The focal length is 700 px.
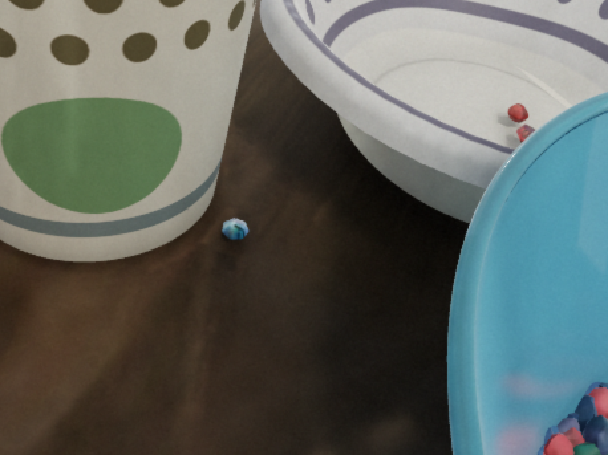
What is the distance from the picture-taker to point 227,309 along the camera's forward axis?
160 millimetres

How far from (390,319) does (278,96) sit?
0.090 metres

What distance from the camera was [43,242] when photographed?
0.521ft

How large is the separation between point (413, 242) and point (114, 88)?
0.292 feet

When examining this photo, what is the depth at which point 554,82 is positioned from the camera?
0.249m

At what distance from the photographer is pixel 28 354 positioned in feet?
0.480

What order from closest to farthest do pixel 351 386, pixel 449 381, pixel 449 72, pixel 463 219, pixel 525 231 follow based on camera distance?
pixel 449 381 < pixel 525 231 < pixel 351 386 < pixel 463 219 < pixel 449 72

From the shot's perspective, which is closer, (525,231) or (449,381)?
(449,381)

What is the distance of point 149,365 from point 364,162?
0.088m

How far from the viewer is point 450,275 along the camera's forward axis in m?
0.177

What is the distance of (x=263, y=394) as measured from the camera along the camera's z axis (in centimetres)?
14.6

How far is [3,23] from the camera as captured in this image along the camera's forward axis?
0.374 ft

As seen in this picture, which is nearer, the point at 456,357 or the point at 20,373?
the point at 456,357

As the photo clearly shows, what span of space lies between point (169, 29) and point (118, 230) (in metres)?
0.053

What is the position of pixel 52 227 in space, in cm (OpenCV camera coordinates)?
(-5.3, 0.0, 15.4)

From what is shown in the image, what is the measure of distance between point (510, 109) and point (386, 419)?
0.389 ft

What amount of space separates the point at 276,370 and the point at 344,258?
38 millimetres

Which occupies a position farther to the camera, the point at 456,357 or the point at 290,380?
the point at 290,380

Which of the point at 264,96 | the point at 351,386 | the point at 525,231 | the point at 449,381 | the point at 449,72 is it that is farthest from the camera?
the point at 449,72

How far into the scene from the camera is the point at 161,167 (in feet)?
0.488

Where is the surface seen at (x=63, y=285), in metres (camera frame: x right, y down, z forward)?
(-0.052, 0.013, 0.159)

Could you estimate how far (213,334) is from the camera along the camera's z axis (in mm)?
155

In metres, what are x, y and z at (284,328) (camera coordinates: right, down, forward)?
(-0.004, 0.022, 0.159)
